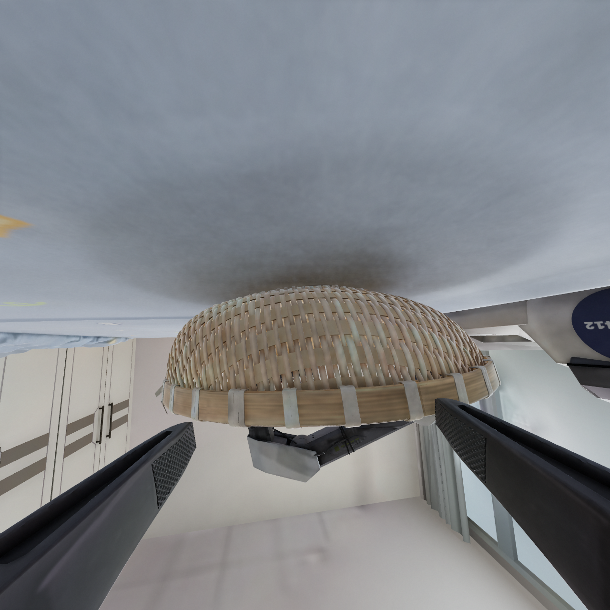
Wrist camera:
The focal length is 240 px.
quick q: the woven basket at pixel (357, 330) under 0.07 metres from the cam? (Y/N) N.
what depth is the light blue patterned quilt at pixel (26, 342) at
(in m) 0.616 metres.
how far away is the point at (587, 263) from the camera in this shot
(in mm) 167 millimetres.
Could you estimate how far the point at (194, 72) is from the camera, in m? 0.042 metres.
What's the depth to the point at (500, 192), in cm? 8.0 centimetres.
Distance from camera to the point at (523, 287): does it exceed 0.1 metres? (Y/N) Y.
